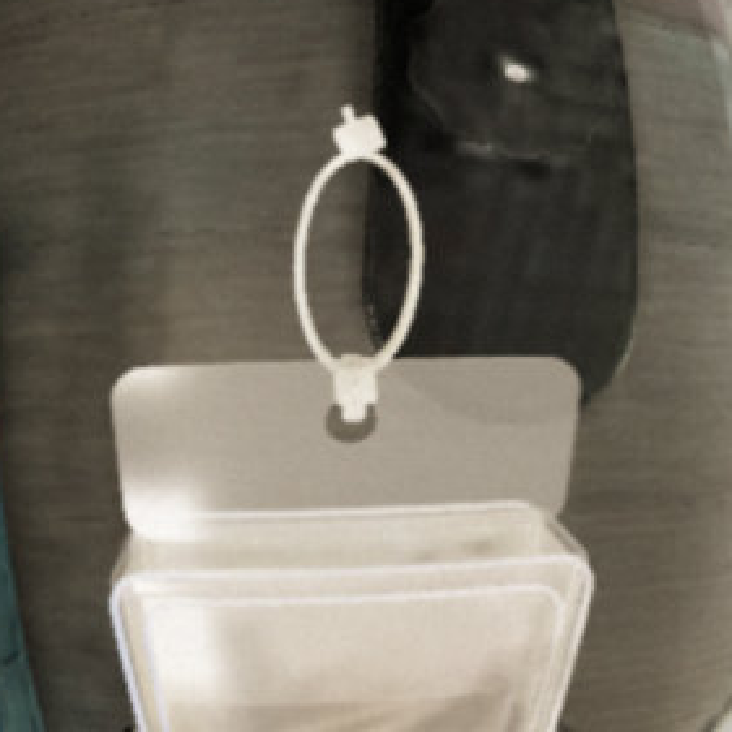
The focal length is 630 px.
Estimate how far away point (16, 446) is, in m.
0.165
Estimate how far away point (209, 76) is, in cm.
16.2
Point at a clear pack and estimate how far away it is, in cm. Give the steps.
Pixel: (412, 722)
Edge pixels: (127, 523), (556, 523)
Size in pixels = 556 − 127 = 429 px
True size ≈ 5.5 cm
Depth = focal length × true size / size in pixels = 630 × 5.5 / 429 = 8.1 cm
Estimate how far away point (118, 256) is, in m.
0.163
